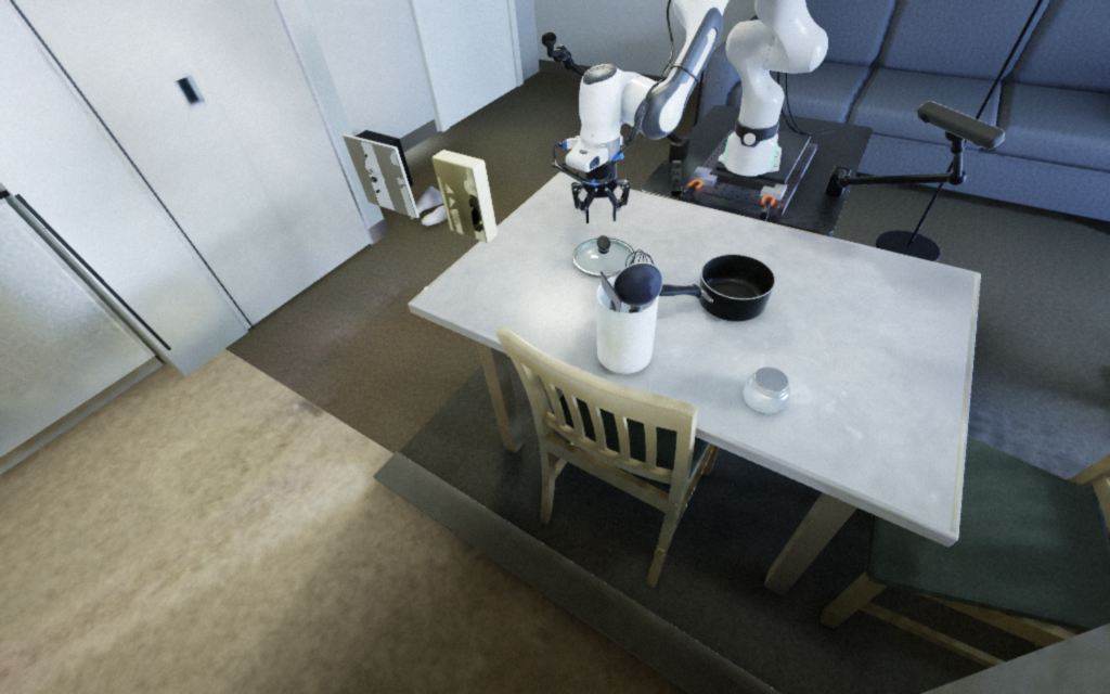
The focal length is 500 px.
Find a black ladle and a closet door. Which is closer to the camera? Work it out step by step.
Black ladle: pixel (635, 286), depth ≈ 81.3 cm
Closet door: pixel (270, 148), depth ≈ 216.2 cm
Compare the depths: 81.3 < 216.2
Closer to the camera: black ladle
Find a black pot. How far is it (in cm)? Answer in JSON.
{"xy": [724, 293], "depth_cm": 121.4}
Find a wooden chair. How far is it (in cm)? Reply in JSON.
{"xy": [621, 422], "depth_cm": 99.9}
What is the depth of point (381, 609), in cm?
148.8
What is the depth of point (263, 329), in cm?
238.8
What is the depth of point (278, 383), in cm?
214.4
